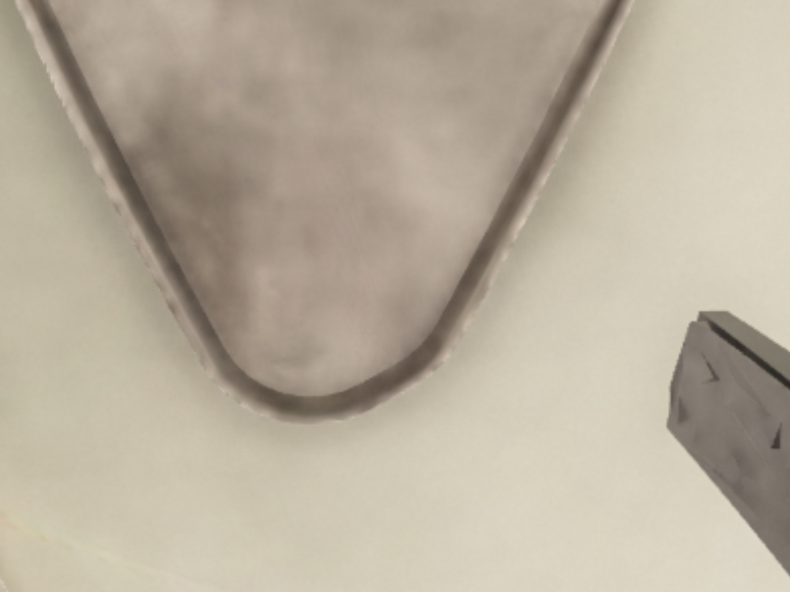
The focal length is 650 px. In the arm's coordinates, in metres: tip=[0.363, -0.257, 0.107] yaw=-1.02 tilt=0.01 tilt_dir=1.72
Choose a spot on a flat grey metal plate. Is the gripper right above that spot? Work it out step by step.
Flat grey metal plate: pixel (314, 227)
Going straight down, the gripper lands at: (322, 265)
Error right in the picture ≈ -0.002 m
Error up in the picture ≈ 0.007 m
Picture right, in the arm's axes = (cos(yaw), sin(yaw)) = (cos(-1.02), sin(-1.02)) = (0.523, -0.852)
Picture up, in the arm's axes = (-sin(yaw), cos(yaw)) = (0.852, 0.523)
Move = error right × picture right + error up × picture up = -0.002 × (0.523, -0.852) + 0.007 × (0.852, 0.523) = (0.005, 0.005) m
Goal = tip + move = (0.363, -0.257) + (0.005, 0.005) = (0.368, -0.252) m
Distance to move = √(0.005² + 0.005²) = 0.007 m
Lined up (within 0.02 m)? 0.007 < 0.02, so yes
